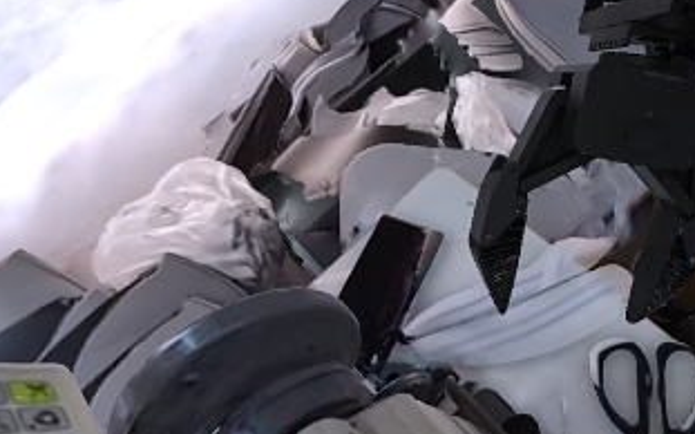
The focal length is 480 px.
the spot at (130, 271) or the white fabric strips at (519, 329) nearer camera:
The white fabric strips at (519, 329)
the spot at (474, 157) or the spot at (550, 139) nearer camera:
The spot at (550, 139)
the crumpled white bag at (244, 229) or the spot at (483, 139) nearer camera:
The spot at (483, 139)
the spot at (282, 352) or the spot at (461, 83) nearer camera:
The spot at (282, 352)
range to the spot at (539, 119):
26cm
